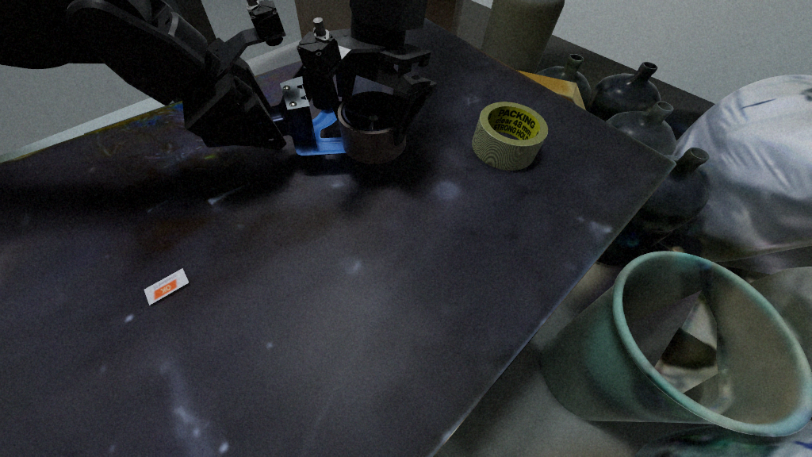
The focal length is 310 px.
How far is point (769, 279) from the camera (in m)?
0.724
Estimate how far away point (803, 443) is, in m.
0.544
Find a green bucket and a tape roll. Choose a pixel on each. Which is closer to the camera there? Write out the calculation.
Green bucket: at (677, 365), depth ≈ 62.7 cm
Tape roll: at (500, 117), depth ≈ 49.4 cm
Depths: 49.4 < 62.7
Answer: tape roll
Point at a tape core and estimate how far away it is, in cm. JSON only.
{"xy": [387, 151], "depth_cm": 38.8}
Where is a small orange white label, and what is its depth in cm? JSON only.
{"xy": [169, 286], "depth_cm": 33.2}
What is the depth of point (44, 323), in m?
0.306
